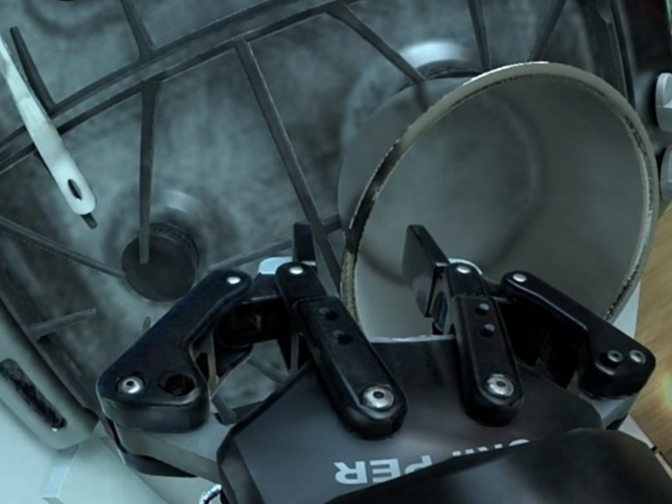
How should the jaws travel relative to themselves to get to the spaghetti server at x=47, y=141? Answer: Shift 0.178 metres to the left, 0.034 metres up and 0.075 metres forward.
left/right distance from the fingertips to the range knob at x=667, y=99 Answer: It's 0.289 metres to the right.
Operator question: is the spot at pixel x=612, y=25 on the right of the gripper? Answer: yes
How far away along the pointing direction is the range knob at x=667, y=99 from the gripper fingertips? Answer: Estimated 0.103 metres.
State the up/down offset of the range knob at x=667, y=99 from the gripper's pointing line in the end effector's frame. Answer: Approximately 0.073 metres up.
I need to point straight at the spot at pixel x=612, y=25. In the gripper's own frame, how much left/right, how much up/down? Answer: The sideways and vertical offset from the gripper's axis to the spot at pixel x=612, y=25 is 0.203 metres to the right and 0.120 metres up.
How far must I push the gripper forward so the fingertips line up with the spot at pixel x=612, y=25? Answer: 0.093 metres in the pointing direction.
